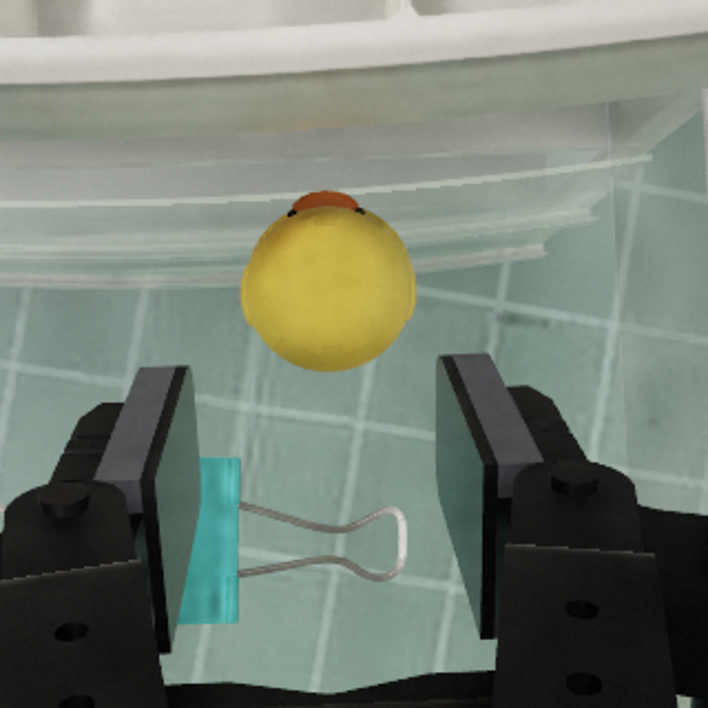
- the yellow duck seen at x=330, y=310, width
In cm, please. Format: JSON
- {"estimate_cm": 3.4}
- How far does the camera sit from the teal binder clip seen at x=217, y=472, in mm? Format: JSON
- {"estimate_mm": 237}
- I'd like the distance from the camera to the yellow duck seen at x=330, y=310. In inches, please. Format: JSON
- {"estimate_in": 8.4}
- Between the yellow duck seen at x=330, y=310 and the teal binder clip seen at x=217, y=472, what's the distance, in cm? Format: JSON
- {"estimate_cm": 4.6}
